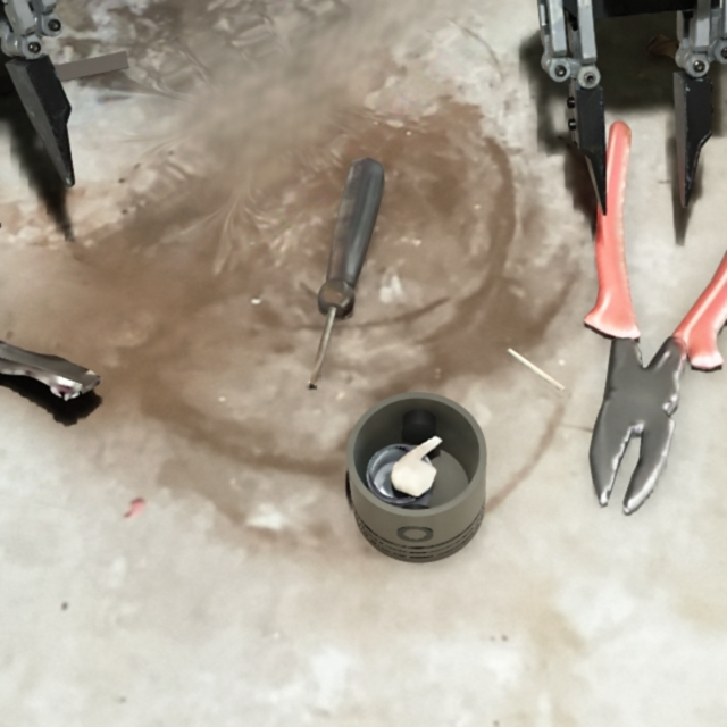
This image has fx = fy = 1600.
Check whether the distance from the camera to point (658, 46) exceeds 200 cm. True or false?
False
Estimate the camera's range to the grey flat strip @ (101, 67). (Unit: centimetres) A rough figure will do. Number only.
89
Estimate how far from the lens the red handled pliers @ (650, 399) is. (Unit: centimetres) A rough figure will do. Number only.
75
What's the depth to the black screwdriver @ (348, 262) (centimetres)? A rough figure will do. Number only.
79
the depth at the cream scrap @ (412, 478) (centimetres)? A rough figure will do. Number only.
70
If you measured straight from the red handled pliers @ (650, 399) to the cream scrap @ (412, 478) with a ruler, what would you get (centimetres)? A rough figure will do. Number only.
12
